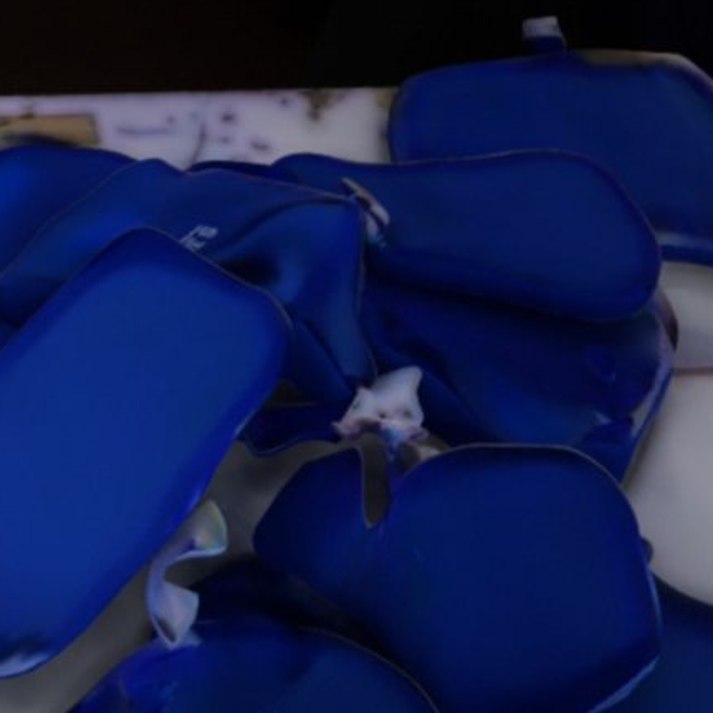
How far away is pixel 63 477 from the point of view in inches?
43.34

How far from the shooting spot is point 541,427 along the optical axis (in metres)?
1.194

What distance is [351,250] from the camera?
1212 millimetres

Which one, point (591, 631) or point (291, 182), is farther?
point (291, 182)

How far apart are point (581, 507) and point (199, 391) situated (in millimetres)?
200

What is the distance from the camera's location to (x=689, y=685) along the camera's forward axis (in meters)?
1.160

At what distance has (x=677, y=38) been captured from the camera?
2.294 metres

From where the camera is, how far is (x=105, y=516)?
109.1cm

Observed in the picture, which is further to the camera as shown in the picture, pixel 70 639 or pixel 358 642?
pixel 358 642

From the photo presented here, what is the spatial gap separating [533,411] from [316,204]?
15.9 centimetres

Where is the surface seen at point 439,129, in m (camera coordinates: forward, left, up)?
(1.350, -0.049, 0.133)

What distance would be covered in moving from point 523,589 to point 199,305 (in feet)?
0.708

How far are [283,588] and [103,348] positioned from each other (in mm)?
150

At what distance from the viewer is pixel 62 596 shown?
1.069 metres

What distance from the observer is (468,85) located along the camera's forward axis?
1.377 m

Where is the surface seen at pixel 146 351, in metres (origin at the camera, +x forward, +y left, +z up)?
(1.142, 0.105, 0.002)

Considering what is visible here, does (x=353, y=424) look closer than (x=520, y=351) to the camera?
Yes
